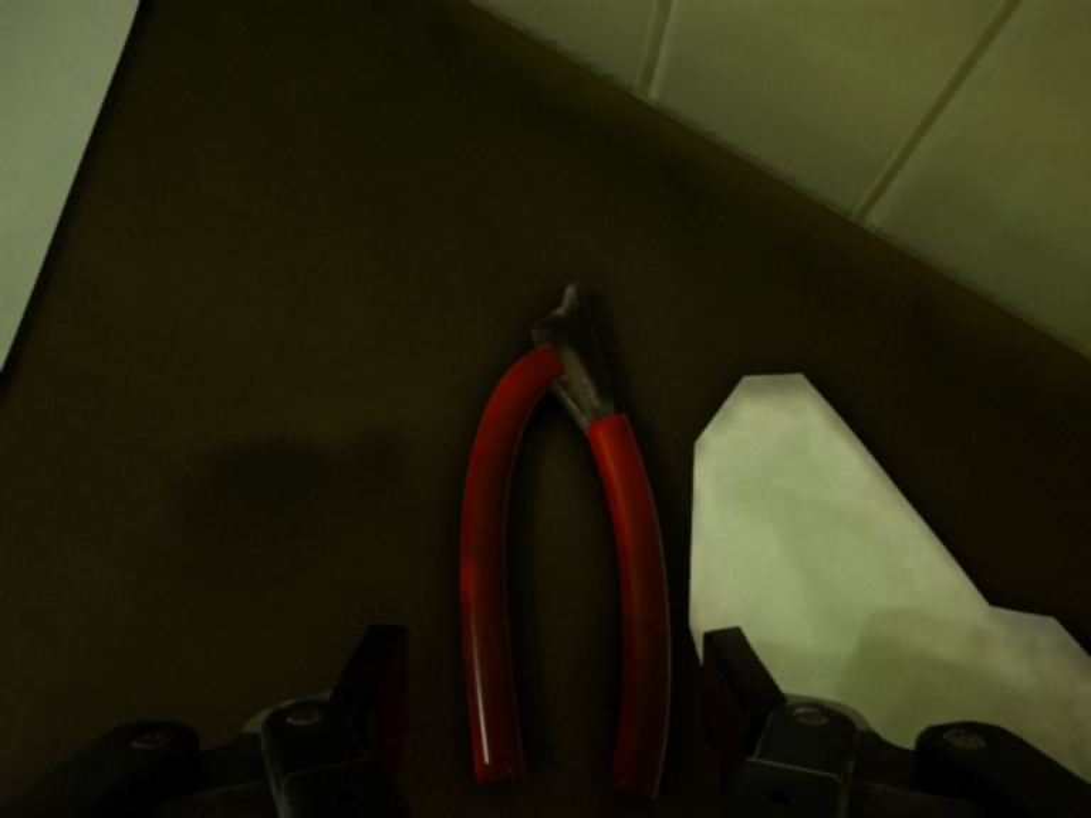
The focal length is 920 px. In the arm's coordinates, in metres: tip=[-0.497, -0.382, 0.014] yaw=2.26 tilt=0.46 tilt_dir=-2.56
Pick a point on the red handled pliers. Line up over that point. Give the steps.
Red handled pliers: at (632, 513)
Where the gripper would land: (544, 679)
Error right in the picture ≈ 0.021 m
Error up in the picture ≈ 0.038 m
Picture right, in the arm's axes = (cos(yaw), sin(yaw)) = (cos(2.26), sin(2.26)) = (-0.636, 0.772)
Picture up, in the arm's axes = (-sin(yaw), cos(yaw)) = (-0.772, -0.636)
Move = error right × picture right + error up × picture up = 0.021 × (-0.636, 0.772) + 0.038 × (-0.772, -0.636) = (-0.043, -0.008) m
Target = tip + move = (-0.497, -0.382) + (-0.043, -0.008) = (-0.540, -0.390) m
Length of the move = √((-0.043)² + (-0.008)²) = 0.044 m
Lined up before the move (within 0.02 m)? 0.044 ≥ 0.02, so no
